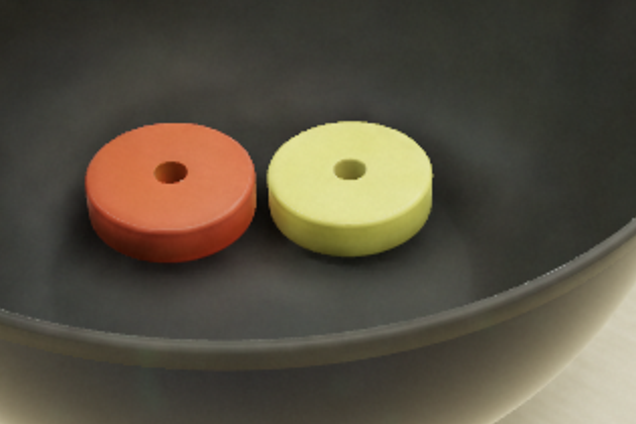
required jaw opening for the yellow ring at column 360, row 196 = 0.035 meters
